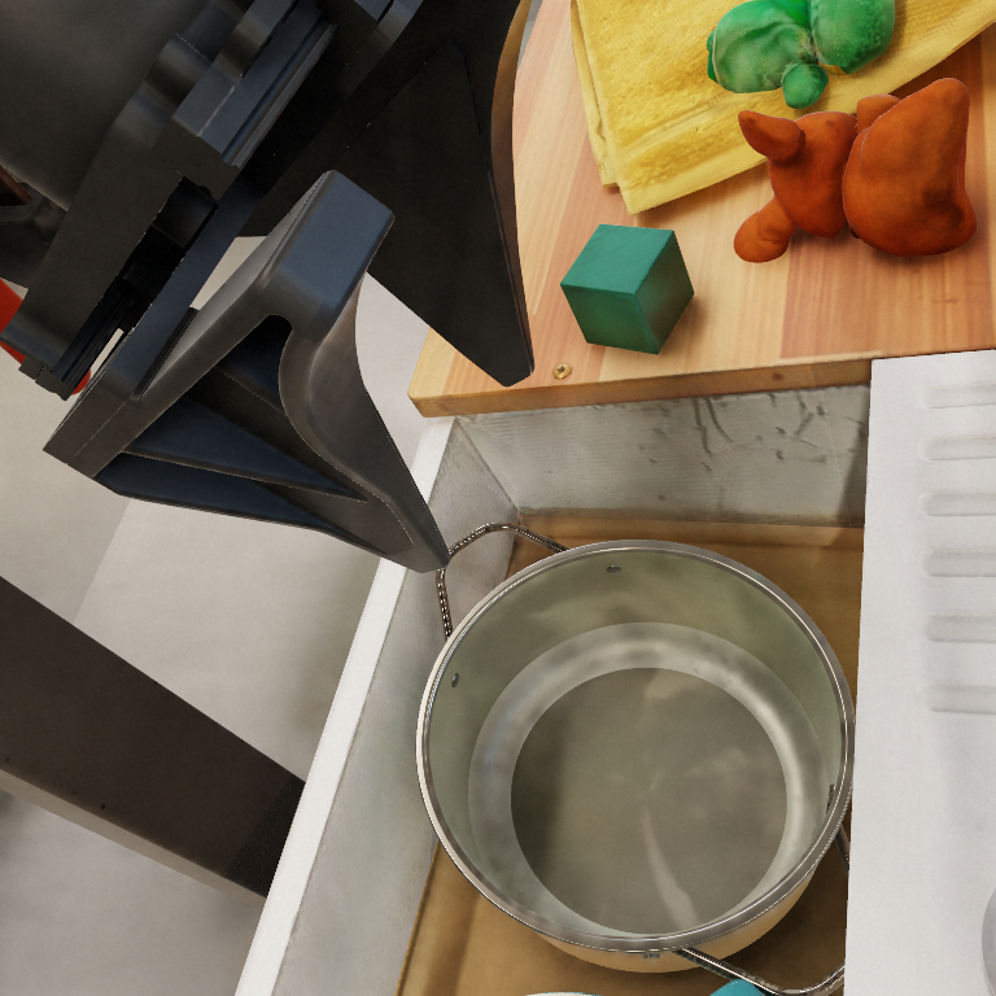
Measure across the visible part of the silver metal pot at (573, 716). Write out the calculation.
Real size ≈ 13.1 cm
Edges: (615, 968), (668, 542)
Size in the image = √((668 - 615)² + (968 - 542)²) = 429 px
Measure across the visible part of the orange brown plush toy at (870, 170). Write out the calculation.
Real size ≈ 5.9 cm
Edges: (769, 177), (964, 165)
Size in the image = √((964 - 769)² + (177 - 165)²) = 195 px
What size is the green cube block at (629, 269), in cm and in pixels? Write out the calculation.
Real size ≈ 4.1 cm
Edges: (617, 348), (637, 227)
Size in the image = √((637 - 617)² + (348 - 227)²) = 123 px
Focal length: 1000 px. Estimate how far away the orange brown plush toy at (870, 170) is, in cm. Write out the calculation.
Depth = focal length × real size / size in the image = 1000 × 5.9 / 195 = 30.3 cm
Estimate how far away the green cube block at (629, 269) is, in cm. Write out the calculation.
Depth = focal length × real size / size in the image = 1000 × 4.1 / 123 = 33.3 cm
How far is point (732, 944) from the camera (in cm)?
29.2
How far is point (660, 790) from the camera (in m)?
0.348
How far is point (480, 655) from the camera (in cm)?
34.4
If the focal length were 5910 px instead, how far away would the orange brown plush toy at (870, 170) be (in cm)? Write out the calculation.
Depth = focal length × real size / size in the image = 5910 × 5.9 / 195 = 178.8 cm
